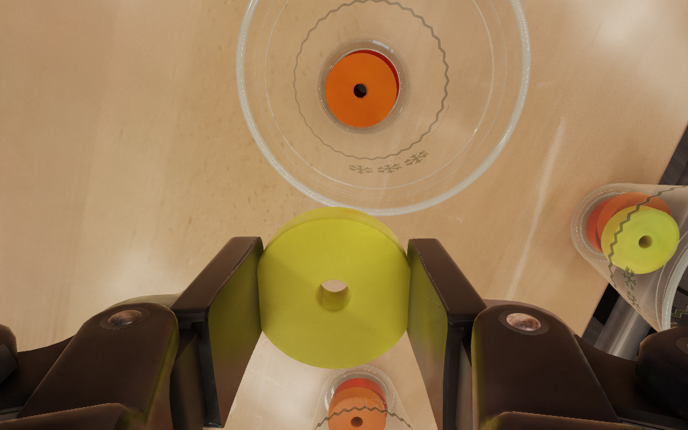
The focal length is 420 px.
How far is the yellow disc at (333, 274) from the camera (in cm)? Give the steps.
Physical span ≈ 3.8 cm
Endpoints: (333, 206), (333, 368)
Span in pixels = 368 - 206 = 162 px
Distance from the camera = focal length × physical span / span in pixels = 420 × 3.8 / 162 = 9.9 cm
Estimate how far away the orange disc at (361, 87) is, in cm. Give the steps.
Physical span ≈ 3.6 cm
Endpoints: (361, 53), (361, 127)
Span in pixels = 127 - 53 = 74 px
Distance from the camera = focal length × physical span / span in pixels = 420 × 3.6 / 74 = 20.4 cm
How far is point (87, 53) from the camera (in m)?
0.234
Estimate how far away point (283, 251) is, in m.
0.091
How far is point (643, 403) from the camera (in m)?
0.047
